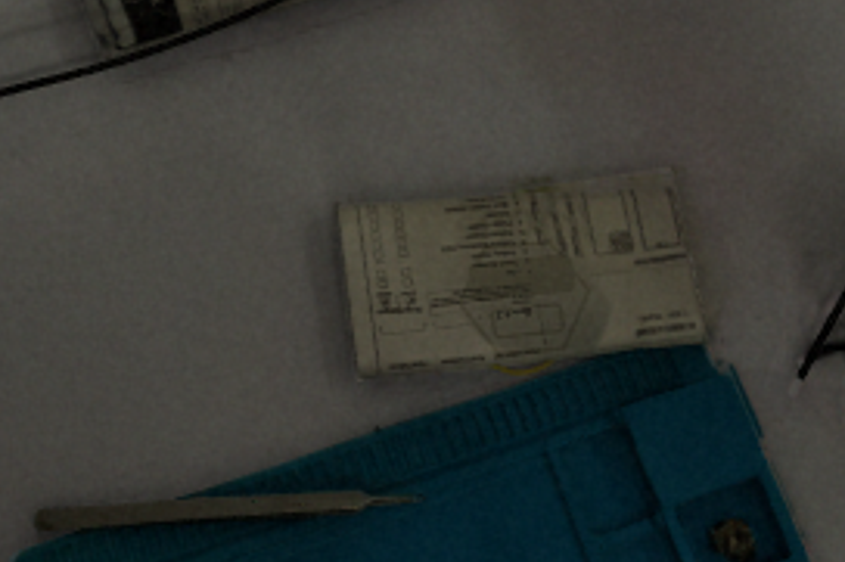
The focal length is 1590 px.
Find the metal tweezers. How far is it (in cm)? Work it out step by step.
Location: (69, 516)
Opposite edges: (34, 520), (422, 498)
Size in pixels = √((422 − 34)² + (520 − 498)²) = 389 px
Actual size ≈ 15.4 cm
Depth = focal length × actual size ÷ size in pixels = 1590 × 15.4 ÷ 389 = 62.9 cm
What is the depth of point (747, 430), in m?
0.679
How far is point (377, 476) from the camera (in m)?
0.659
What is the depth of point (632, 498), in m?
0.670
